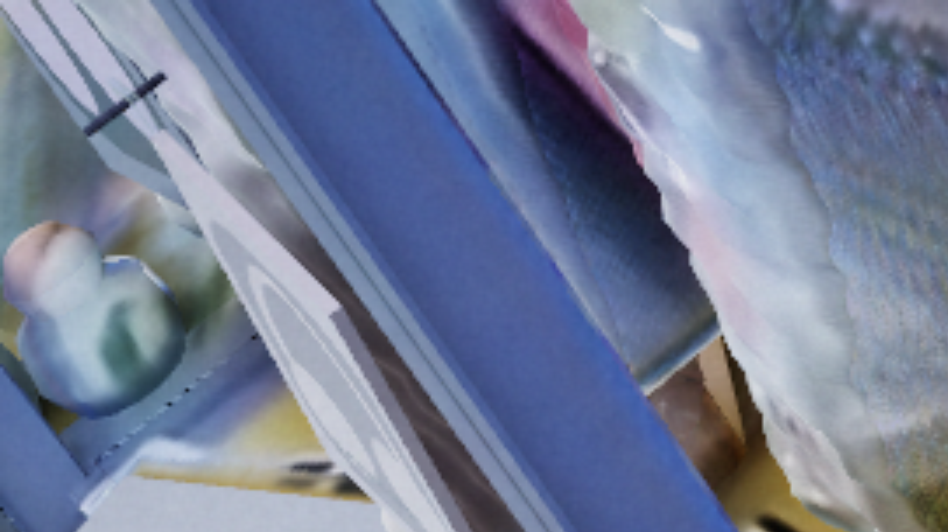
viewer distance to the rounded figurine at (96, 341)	2.00 m
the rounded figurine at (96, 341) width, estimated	0.06 m
